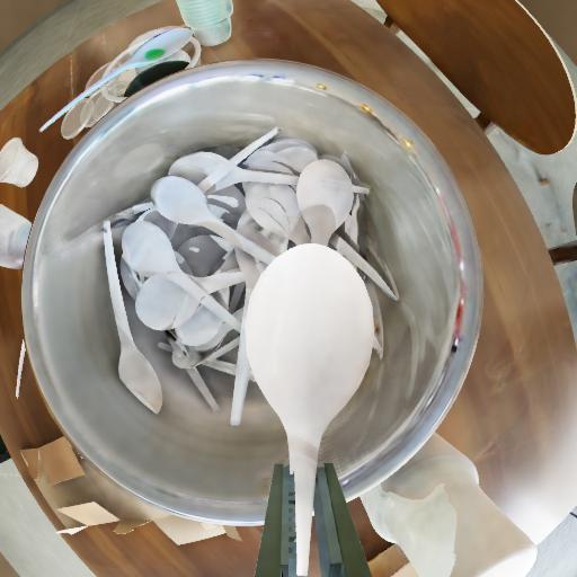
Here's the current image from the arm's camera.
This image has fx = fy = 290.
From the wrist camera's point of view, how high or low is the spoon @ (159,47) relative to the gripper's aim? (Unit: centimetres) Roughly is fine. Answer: up by 30 centimeters
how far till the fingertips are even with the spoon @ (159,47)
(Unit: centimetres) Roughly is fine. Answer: 9 centimeters
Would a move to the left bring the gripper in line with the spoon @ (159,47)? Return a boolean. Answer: true
